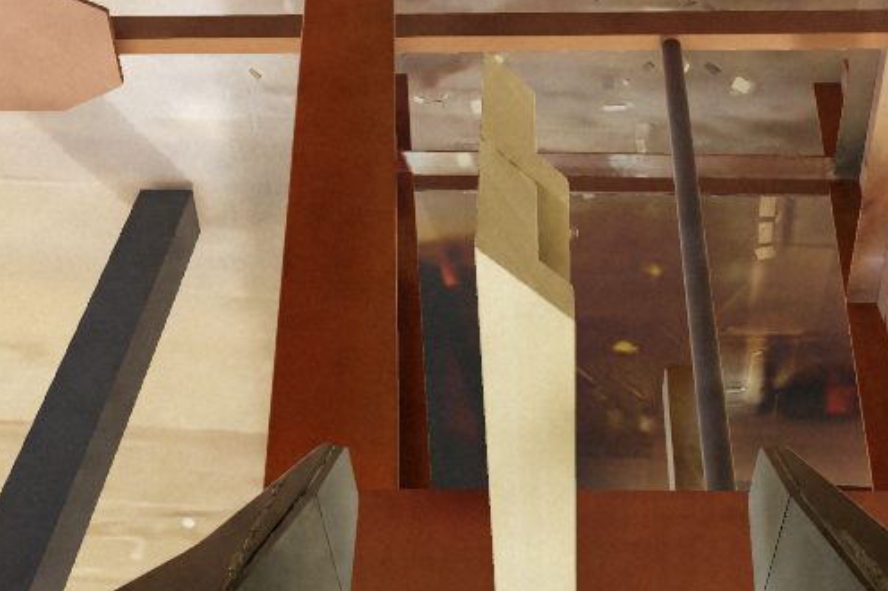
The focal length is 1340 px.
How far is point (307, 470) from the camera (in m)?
0.135
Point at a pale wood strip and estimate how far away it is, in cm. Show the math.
Pixel: (541, 563)
Edge pixels: (494, 556), (574, 551)
Size in the image = √((574 - 494)² + (556 - 551)²) = 80 px
Actual size ≈ 1.0 cm
Distance = focal length × actual size / size in the image = 1340 × 1.0 / 80 = 16.8 cm
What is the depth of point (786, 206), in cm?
133.8
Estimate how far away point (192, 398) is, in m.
1.522
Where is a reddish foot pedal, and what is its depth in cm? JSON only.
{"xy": [70, 51], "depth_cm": 78.0}
